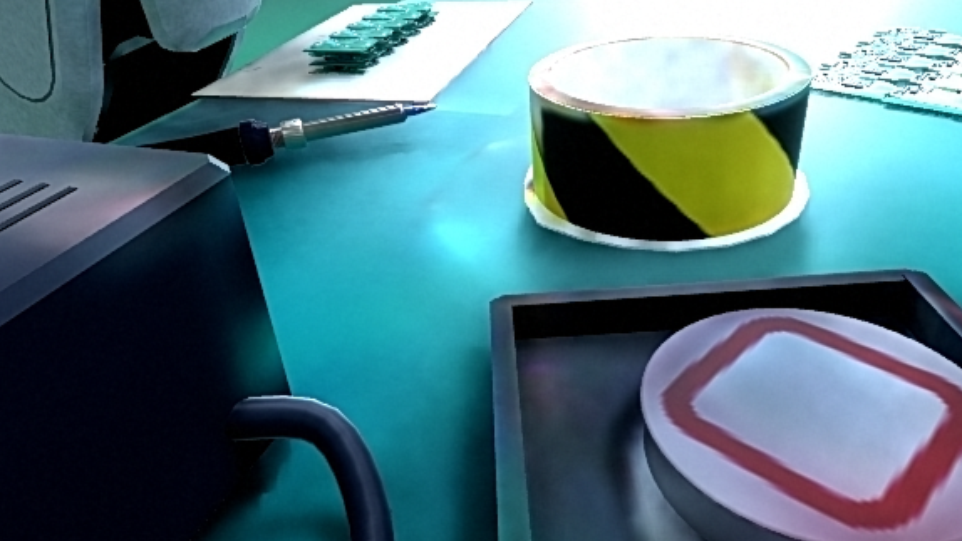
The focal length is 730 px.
What distance separates the white work mat at (456, 46) from the green circuit board panel at (377, 32) (cm)? No need to be exact. Format: JSON
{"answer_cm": 5}
how wide the hazard tape roll at (612, 175) is (cm)? No need to be exact. Format: JSON
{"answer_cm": 8}
Which object has the greater depth, the black handled soldering iron at (243, 148) or the green circuit board panel at (377, 32)? Format: JSON
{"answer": "green circuit board panel"}
What's the distance from my viewpoint to the white work mat at (456, 46) (cm)? No need to be exact. Format: JSON
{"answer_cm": 43}
